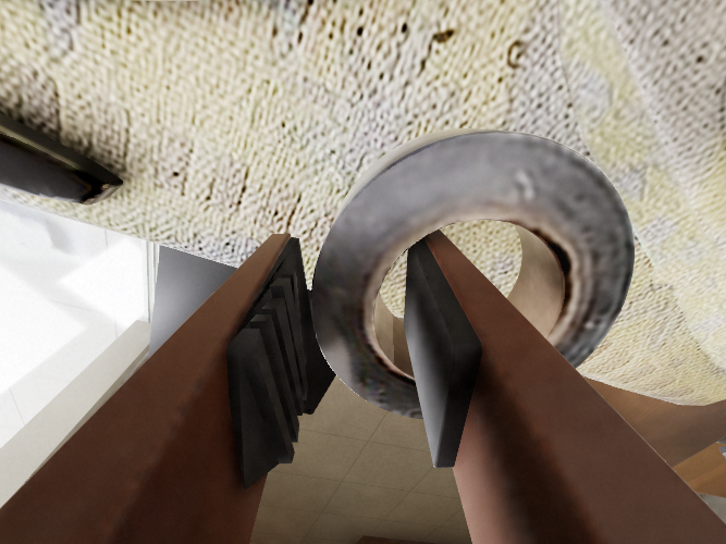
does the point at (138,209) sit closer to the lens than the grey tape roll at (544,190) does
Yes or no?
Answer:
no
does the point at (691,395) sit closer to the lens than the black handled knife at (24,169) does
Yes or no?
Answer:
no
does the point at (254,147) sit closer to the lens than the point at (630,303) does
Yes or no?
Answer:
yes
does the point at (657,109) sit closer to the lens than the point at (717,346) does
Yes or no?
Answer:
yes
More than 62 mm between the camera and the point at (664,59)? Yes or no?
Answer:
yes
